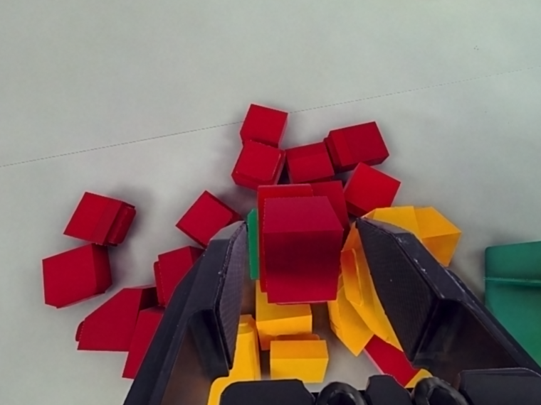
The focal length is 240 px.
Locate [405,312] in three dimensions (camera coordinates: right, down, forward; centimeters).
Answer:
(3.9, 3.1, 6.6)

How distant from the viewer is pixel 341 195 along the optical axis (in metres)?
0.151

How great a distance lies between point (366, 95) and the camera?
20.7 centimetres

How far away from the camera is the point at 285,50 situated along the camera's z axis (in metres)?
0.223

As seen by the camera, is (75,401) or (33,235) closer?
(75,401)

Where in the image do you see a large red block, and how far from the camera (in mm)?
(292,231), 92 mm

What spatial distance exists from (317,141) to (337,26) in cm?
13.5

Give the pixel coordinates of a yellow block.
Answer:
[287, 356]

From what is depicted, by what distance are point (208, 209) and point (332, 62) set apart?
0.182m

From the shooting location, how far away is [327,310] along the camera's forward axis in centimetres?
16.4

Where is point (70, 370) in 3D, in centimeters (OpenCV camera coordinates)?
(-12.6, 10.5, 16.2)

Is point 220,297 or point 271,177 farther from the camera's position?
point 271,177

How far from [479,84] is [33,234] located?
39.5 centimetres

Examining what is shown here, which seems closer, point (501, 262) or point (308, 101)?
point (501, 262)

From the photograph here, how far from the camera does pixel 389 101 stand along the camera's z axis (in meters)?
0.205

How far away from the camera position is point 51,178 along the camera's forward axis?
0.644 feet

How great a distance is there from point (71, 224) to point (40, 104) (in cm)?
13.0

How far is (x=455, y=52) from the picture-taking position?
21.6 centimetres

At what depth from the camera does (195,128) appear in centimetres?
20.4
